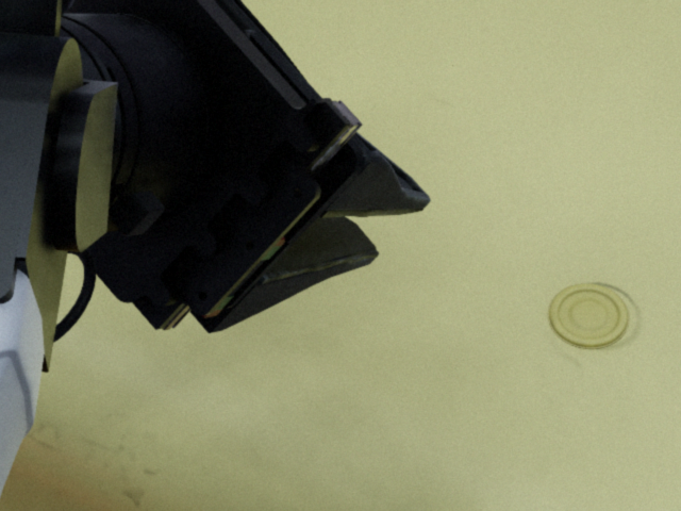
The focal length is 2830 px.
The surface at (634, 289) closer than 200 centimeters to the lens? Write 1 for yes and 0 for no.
1
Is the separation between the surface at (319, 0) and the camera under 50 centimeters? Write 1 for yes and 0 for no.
0
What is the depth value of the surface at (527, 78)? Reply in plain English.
Close to 97.2 centimeters.
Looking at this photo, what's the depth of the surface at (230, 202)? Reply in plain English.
I'd estimate 74.6 centimeters.
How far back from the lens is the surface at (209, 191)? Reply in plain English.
The depth is 74.5 centimeters.
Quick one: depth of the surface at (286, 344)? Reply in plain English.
Close to 89.9 centimeters.
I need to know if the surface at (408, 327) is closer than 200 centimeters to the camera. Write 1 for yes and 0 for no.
1
